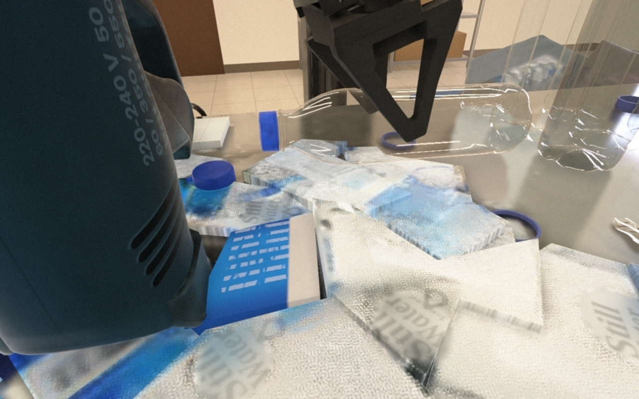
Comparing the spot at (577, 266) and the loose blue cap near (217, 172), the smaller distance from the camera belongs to the spot at (577, 266).
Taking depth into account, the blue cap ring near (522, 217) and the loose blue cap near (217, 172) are 20.1 cm apart.
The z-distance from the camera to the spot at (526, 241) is 17.1 cm.
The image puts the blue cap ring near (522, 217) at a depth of 20.9 cm.
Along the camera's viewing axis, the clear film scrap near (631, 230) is 19.6 cm out.
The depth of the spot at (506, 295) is 14.4 cm.
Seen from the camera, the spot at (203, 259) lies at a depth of 15.6 cm.
